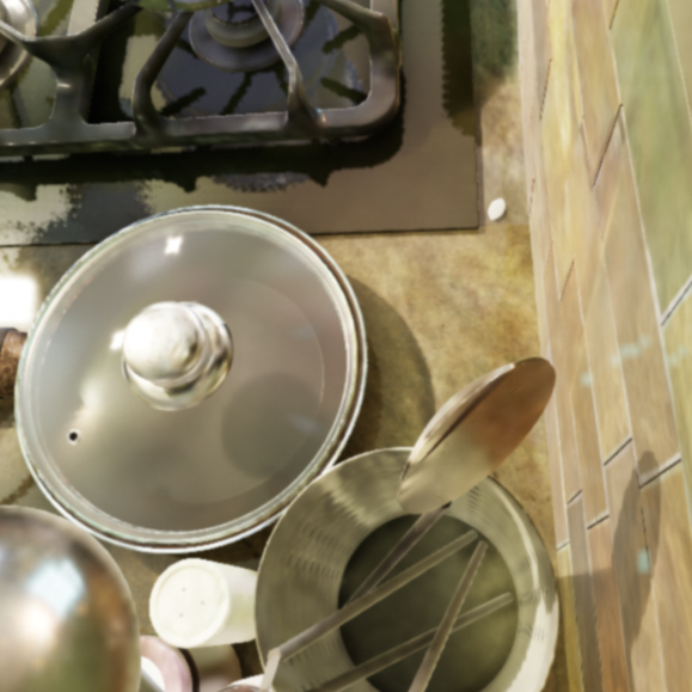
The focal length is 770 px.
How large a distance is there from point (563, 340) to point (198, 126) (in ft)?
0.933

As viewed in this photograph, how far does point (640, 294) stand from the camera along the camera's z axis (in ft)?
0.725

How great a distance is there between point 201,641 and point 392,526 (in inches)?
5.03

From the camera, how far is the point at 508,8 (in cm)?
53.6

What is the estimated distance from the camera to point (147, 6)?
0.487m

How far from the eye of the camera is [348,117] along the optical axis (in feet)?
1.599

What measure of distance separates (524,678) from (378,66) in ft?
1.223

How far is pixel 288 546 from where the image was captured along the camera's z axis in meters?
0.289

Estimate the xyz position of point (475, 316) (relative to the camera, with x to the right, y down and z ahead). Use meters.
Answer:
(0.079, -0.019, 0.465)

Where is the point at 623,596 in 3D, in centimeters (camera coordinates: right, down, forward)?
(9.5, 8.5, 26.6)

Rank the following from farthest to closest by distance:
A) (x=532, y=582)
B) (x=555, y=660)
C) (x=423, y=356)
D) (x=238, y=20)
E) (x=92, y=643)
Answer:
(x=238, y=20)
(x=423, y=356)
(x=555, y=660)
(x=532, y=582)
(x=92, y=643)

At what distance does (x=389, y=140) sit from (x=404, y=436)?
0.653 feet

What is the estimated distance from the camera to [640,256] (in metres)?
0.218

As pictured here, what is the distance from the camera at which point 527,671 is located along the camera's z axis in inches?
11.40

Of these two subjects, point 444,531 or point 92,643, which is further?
point 444,531

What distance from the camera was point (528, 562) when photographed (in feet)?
1.009

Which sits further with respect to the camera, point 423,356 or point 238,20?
point 238,20

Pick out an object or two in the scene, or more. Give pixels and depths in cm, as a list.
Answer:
- glass pot lid [176, 435]: 40.8 cm
